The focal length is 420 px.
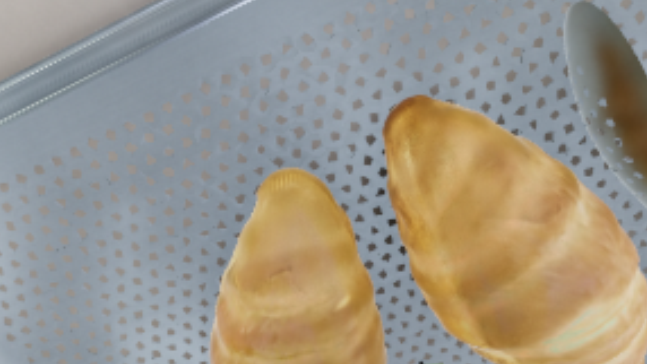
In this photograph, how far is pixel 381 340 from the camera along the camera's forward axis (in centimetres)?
15.4

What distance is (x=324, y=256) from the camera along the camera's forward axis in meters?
0.140

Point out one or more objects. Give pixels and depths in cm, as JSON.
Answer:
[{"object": "metal baking tray", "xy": [184, 37], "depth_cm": 15.9}]

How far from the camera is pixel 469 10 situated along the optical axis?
0.164 meters

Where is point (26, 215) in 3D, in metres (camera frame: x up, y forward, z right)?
(-0.017, 0.170, -0.120)

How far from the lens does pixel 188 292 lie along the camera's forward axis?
7.08 inches

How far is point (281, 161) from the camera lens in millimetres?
171

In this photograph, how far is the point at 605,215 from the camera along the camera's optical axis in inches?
5.62

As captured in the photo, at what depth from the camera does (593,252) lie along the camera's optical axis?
0.134 m

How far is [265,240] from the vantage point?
141 millimetres
